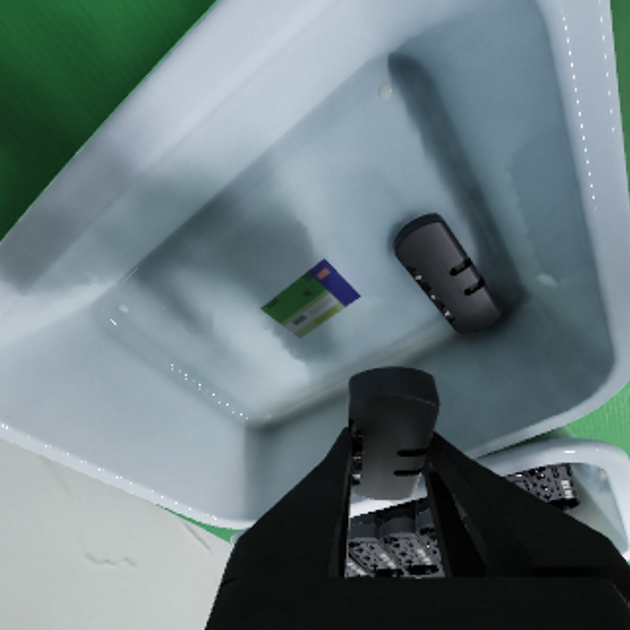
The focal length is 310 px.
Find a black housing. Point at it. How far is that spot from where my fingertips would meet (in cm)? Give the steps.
Where the fingertips would meet: at (386, 439), depth ≈ 13.6 cm
Black housing: at (396, 418), depth ≈ 10.7 cm
Ahead = object depth - fingertip depth = 10.7 - 13.6 = -2.9 cm
Right of the fingertips ≈ 0.1 cm
Down from the fingertips ≈ -1.8 cm
Total distance = sqrt(ahead^2 + right^2 + down^2) = sqrt((-2.9)^2 + 0.1^2 + (-1.8)^2) = 3.4 cm
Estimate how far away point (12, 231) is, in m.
0.10
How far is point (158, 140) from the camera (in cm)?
8.0
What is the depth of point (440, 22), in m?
0.10
